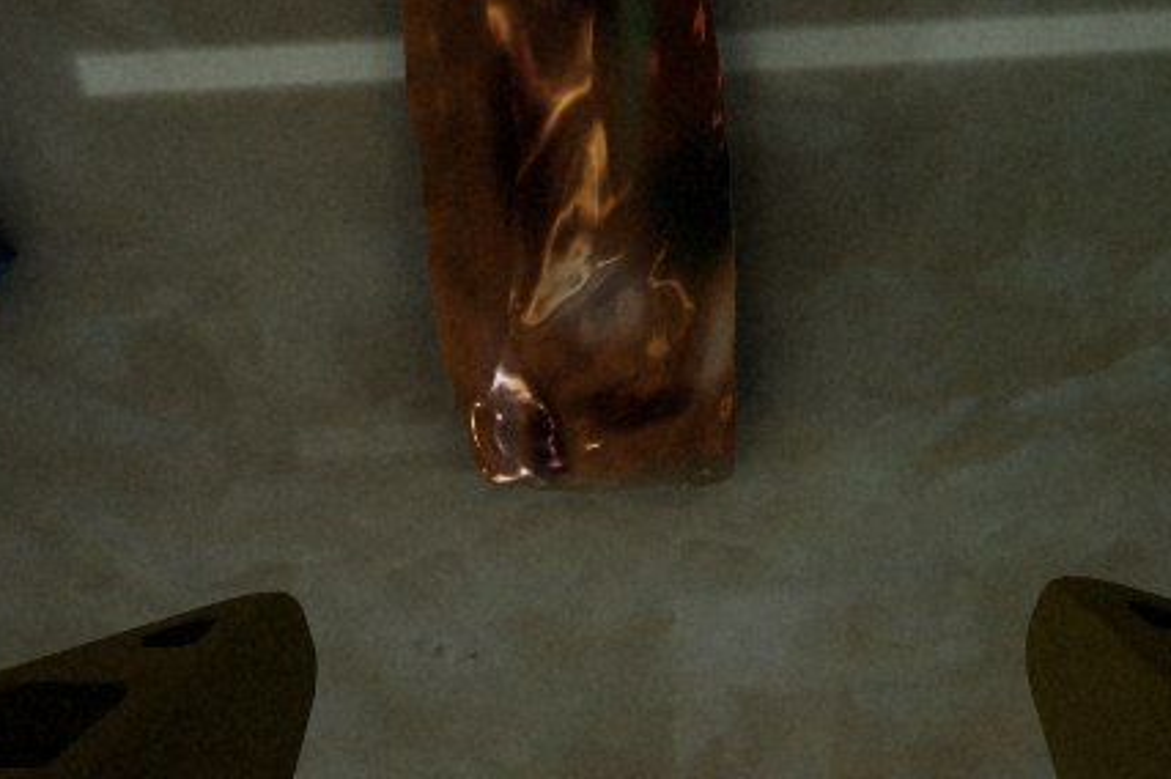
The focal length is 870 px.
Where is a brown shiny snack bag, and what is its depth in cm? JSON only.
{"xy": [593, 122], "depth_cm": 13.1}
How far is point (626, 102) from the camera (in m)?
0.133
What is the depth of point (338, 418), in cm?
18.4
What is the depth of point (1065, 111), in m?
0.163
